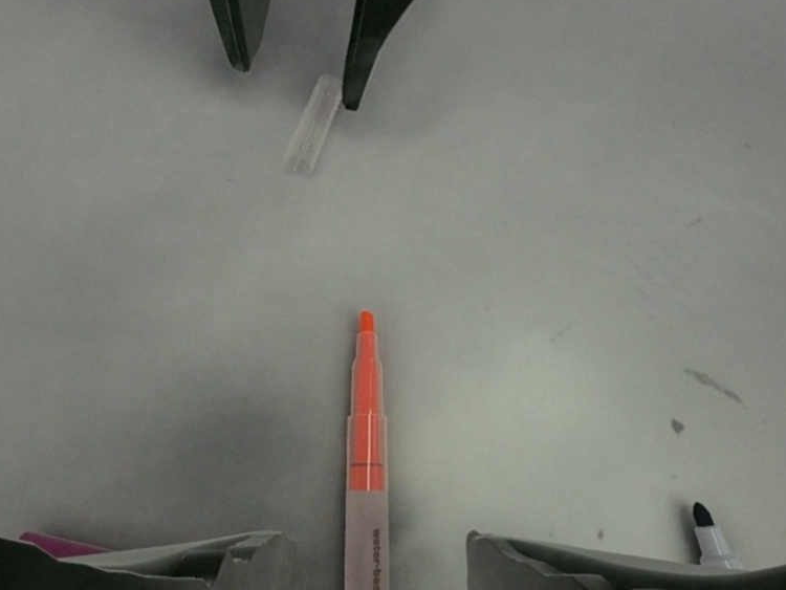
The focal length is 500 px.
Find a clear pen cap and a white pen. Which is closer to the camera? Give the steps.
Clear pen cap: pixel (314, 135), depth ≈ 15.8 cm
White pen: pixel (716, 553), depth ≈ 11.3 cm
Compare the depths: 11.3 < 15.8
Closer: white pen
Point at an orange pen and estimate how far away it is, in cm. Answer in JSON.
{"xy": [369, 553], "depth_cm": 11.0}
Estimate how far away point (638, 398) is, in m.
0.134
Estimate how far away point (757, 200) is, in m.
0.159
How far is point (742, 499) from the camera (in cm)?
12.4
